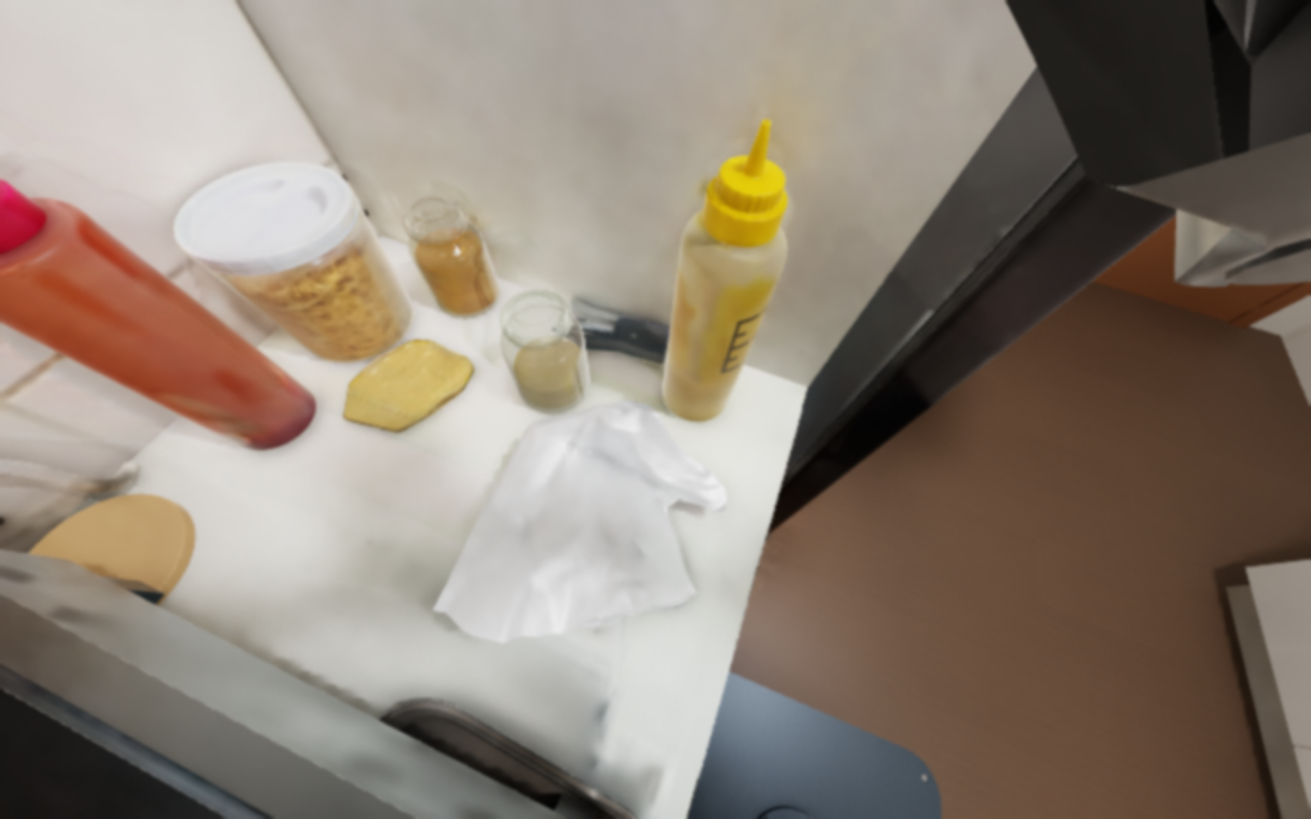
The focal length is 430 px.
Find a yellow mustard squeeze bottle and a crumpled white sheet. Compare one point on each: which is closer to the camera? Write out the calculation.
Yellow mustard squeeze bottle: at (726, 290), depth ≈ 30.2 cm
Crumpled white sheet: at (547, 557), depth ≈ 33.9 cm
Depths: 30.2 < 33.9
Answer: yellow mustard squeeze bottle
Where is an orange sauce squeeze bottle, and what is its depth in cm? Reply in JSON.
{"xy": [72, 277], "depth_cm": 26.3}
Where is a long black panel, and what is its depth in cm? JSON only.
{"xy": [949, 347], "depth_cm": 43.8}
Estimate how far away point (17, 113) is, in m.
0.297
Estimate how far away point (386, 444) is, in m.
0.449
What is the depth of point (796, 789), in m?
0.837
